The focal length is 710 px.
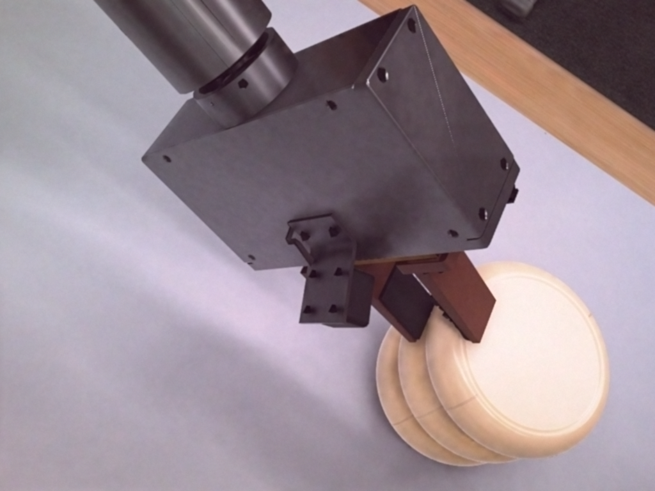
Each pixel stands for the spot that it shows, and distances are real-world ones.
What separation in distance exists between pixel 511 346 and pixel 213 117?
18.8 cm

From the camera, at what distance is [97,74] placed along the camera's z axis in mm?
483

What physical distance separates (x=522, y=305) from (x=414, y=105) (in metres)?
0.166

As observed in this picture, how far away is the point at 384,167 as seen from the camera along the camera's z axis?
0.841 ft

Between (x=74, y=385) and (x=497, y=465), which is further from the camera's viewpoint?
(x=497, y=465)

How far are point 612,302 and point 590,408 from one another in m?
0.194

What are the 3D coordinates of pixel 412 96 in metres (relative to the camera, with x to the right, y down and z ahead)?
(0.029, -0.051, 0.243)

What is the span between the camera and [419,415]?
1.245 feet

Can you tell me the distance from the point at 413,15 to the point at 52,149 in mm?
290

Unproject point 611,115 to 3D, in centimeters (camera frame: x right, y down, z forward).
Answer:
(25.6, -11.7, 64.3)

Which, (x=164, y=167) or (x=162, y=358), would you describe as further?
(x=162, y=358)

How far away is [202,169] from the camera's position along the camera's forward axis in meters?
0.312

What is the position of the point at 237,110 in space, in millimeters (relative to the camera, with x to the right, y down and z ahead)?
(-34, -51, 272)

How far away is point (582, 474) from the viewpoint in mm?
467

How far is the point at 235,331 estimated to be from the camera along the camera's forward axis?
43.8 cm

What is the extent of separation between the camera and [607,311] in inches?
20.76

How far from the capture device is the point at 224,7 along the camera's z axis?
0.826 ft

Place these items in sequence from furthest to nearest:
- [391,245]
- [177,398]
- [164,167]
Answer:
1. [177,398]
2. [164,167]
3. [391,245]

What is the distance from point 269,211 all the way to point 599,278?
0.323 m

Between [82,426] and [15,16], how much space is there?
282mm

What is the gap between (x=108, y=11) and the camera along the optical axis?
0.831ft

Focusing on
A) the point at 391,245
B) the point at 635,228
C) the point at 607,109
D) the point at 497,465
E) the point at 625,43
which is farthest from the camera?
the point at 625,43

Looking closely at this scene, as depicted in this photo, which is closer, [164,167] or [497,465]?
[164,167]
